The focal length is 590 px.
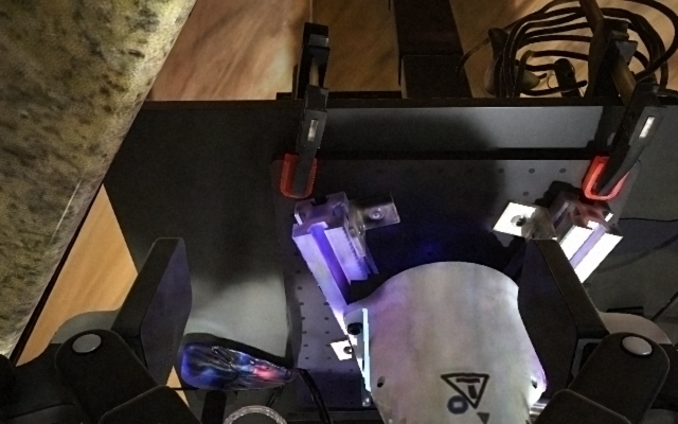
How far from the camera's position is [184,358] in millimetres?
690

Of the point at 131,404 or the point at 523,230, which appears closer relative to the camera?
the point at 131,404

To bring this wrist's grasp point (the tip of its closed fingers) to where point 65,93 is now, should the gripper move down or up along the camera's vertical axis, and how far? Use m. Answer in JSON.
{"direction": "up", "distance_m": 0.073}

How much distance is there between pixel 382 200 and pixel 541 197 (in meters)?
0.137

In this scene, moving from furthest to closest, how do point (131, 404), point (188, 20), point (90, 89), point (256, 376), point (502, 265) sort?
point (188, 20) → point (256, 376) → point (502, 265) → point (90, 89) → point (131, 404)

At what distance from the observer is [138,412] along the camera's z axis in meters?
0.088

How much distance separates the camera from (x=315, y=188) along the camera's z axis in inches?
19.92

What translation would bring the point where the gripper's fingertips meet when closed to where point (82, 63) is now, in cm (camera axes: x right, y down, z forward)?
(-13.9, -8.7, 14.4)

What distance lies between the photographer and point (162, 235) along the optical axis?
0.568 m

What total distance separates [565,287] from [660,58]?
0.447 m

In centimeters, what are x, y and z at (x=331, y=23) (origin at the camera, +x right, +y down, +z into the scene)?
(-1.6, -38.2, 119.4)

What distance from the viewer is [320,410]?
1.863 feet

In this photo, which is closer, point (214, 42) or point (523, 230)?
point (523, 230)

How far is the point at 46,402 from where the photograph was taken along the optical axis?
4.07 inches

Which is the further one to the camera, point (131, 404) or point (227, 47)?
point (227, 47)

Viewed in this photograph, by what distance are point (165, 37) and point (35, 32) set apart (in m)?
0.065

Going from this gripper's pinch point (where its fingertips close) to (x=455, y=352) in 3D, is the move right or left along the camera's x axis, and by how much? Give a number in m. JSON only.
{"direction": "right", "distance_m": 0.085}

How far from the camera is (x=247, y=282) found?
613mm

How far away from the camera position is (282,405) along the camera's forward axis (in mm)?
786

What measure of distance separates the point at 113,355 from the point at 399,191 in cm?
41.5

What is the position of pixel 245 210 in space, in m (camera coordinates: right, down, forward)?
(-0.087, -0.001, 0.543)

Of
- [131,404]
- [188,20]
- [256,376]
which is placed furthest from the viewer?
[188,20]

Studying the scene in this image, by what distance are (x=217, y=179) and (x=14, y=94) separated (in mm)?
211

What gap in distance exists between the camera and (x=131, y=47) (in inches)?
11.90

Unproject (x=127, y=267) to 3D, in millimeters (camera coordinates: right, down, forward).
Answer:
(-620, 163, 1726)

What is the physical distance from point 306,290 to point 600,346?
503 millimetres

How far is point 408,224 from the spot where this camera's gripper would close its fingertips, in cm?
37.3
